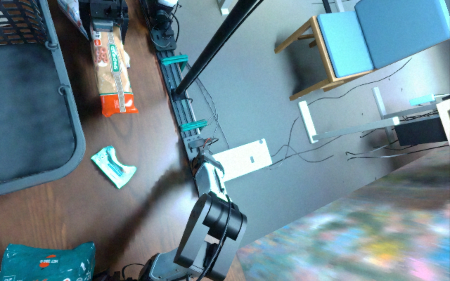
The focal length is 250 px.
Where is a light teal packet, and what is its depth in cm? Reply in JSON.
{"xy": [102, 160], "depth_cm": 73.9}
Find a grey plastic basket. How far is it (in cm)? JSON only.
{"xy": [34, 67], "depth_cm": 70.1}
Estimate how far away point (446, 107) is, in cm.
146.5
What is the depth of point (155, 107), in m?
0.84
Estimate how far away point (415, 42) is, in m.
1.36
